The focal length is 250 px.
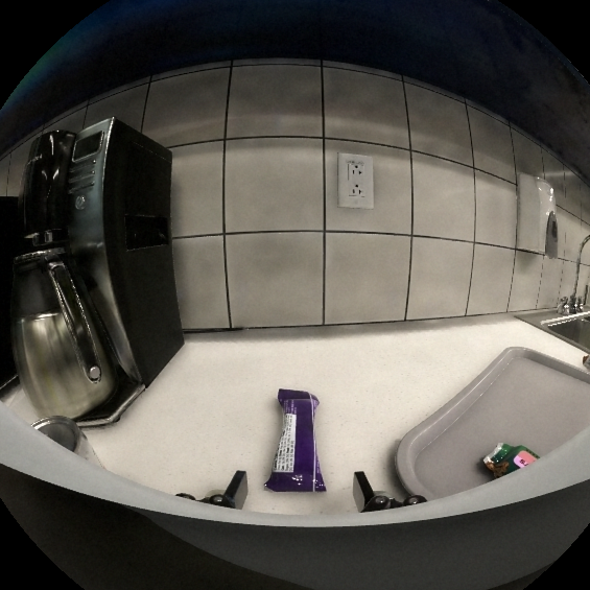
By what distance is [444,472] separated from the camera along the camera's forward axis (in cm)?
15.4

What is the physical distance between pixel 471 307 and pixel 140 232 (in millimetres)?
764

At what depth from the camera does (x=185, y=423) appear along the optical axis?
0.238 m

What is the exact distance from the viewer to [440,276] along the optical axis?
1.741 feet

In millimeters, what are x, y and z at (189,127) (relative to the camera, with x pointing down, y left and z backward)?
(-355, 225, -412)

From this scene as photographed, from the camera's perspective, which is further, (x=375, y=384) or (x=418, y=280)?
(x=418, y=280)

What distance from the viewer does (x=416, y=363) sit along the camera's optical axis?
1.179ft

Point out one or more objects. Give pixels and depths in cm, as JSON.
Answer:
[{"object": "steel coffee carafe", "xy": [65, 349], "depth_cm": 18.5}, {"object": "purple chocolate bar", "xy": [303, 453], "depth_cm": 18.3}]

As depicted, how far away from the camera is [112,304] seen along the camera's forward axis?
0.238 m

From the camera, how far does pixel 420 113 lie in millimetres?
430

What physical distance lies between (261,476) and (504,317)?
0.747 m

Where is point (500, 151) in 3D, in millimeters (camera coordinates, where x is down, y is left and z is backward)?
(-424, -588, -457)

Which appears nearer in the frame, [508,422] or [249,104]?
[508,422]

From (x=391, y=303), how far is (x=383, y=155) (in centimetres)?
33.4

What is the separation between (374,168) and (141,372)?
22.00 inches

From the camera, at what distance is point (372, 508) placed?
0.303ft

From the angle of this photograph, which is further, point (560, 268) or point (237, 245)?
point (560, 268)

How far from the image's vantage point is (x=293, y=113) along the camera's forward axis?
16.62 inches
